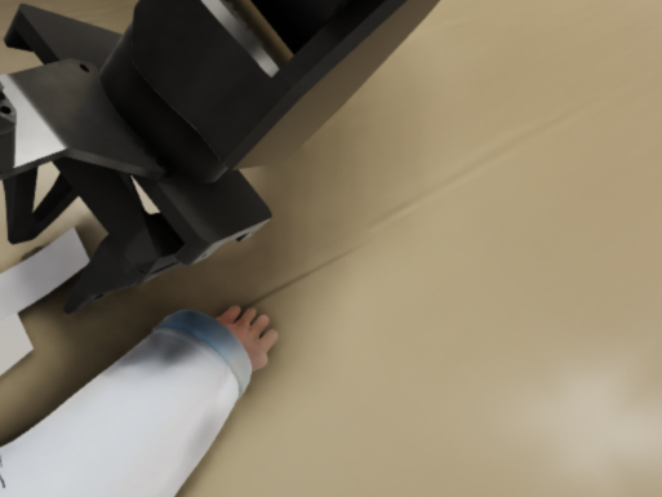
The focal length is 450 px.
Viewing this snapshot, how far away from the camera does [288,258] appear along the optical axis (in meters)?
0.287

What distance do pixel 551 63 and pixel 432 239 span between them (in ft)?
0.868

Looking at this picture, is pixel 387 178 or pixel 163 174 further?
pixel 387 178

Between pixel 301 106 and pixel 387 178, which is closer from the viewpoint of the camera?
pixel 301 106

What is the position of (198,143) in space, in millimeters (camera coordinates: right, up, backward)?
(-47, 34, -148)

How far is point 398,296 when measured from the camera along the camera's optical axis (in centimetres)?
32.1

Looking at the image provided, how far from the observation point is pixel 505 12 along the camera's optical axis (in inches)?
19.81

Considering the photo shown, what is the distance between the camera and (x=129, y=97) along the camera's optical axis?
0.139 meters

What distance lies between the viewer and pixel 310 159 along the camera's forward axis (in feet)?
1.063

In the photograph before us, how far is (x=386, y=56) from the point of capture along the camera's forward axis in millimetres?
164

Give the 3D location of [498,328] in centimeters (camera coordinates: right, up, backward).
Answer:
(11.6, -6.3, -35.7)

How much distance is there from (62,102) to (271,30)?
0.252 ft

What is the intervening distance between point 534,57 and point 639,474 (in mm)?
376

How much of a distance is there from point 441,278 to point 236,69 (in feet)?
0.824

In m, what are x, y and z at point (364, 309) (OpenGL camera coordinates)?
(0.017, -0.042, -0.303)

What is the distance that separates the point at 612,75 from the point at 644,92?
4.8 cm

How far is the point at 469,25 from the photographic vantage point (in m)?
0.468

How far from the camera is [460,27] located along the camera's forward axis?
0.460 meters

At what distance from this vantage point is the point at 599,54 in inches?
22.06

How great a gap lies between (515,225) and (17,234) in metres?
0.363
